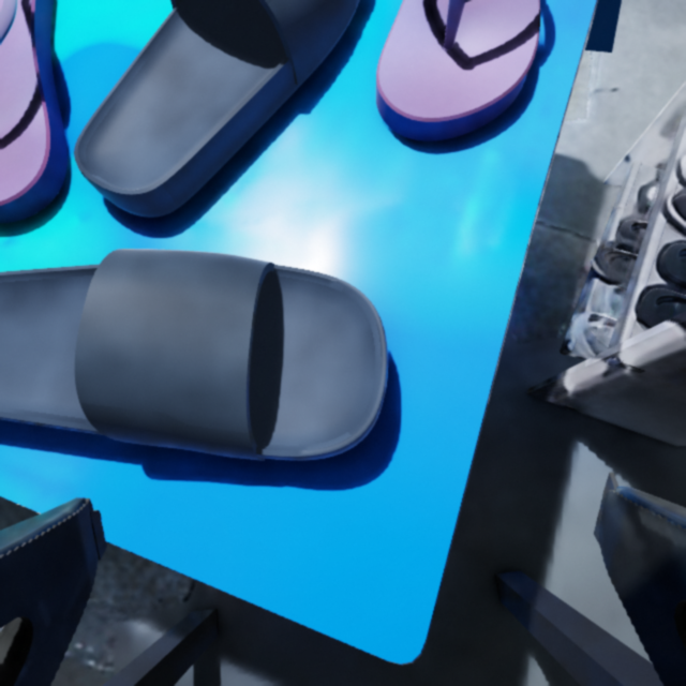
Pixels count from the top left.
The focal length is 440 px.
the depth at the dark gray slide sandal at 196,359? Reply in plain English.
Answer: Measured from the camera, the dark gray slide sandal at 196,359 is 18.4 cm away.
Please report the distance between the lens and the point at 78,133. Reply in plain English.
Answer: From the viewpoint of this photo, the point at 78,133 is 28.8 cm away.
What is the depth value of the point at 18,283? Reply in plain English.
Answer: Along the camera's viewing axis, the point at 18,283 is 23.5 cm out.
Compute the norm of the vector from the point at 78,133 to the dark gray slide sandal at 196,359. Reply in plain English.
Answer: The estimated distance from the dark gray slide sandal at 196,359 to the point at 78,133 is 21.0 cm.
camera to the point at 28,17 longer than camera to the point at 522,611? True or false?
Answer: false
What's the range from the camera to the point at 4,137? Reply in plain English.
Answer: In camera coordinates, the point at 4,137 has a depth of 26.6 cm.
Given the point at 683,135 and the point at 345,566, return the one closer to the camera. Reply in plain English.
Answer: Depth-wise, of the point at 683,135 and the point at 345,566, the nearer is the point at 345,566.
If you measured straight from the point at 4,137 to the point at 522,611 with a ruler, what would you get? Reply in plain English.
Answer: Going straight from the point at 4,137 to the point at 522,611 covers 90.1 cm.
